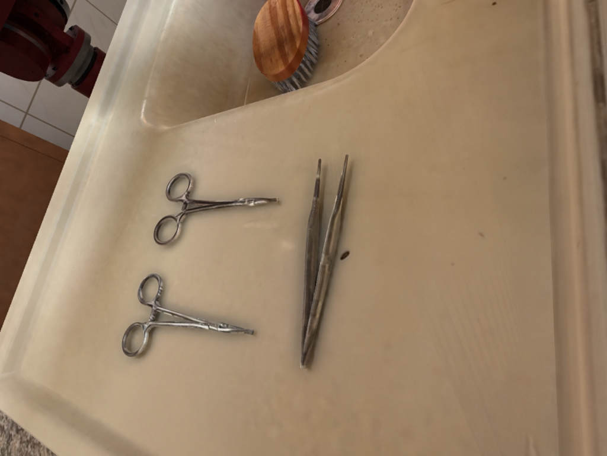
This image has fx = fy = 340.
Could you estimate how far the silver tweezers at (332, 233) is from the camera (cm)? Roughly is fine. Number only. 19
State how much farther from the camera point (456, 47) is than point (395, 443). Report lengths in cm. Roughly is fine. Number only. 4
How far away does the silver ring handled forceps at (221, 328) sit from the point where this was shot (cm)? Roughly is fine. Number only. 21
